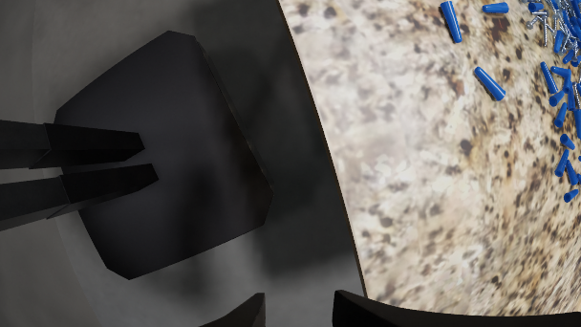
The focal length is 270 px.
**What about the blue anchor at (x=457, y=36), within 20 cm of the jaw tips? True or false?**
true

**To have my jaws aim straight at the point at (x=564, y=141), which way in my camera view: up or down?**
To be aimed dead at the point at (x=564, y=141), I should move in my camera view up.

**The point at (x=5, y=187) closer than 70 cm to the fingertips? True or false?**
true

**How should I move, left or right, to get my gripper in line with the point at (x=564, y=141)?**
From the hand's current position, the point at (x=564, y=141) is to the right.

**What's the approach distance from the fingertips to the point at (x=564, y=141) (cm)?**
Moving straight along its axis, the tool tip reaches the level of the point at (x=564, y=141) after 5.4 cm.

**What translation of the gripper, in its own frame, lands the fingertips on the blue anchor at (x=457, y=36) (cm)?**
In the end effector's own frame, reaching the blue anchor at (x=457, y=36) takes a move of 10.9 cm to the right, 12.3 cm up and 5.3 cm forward.

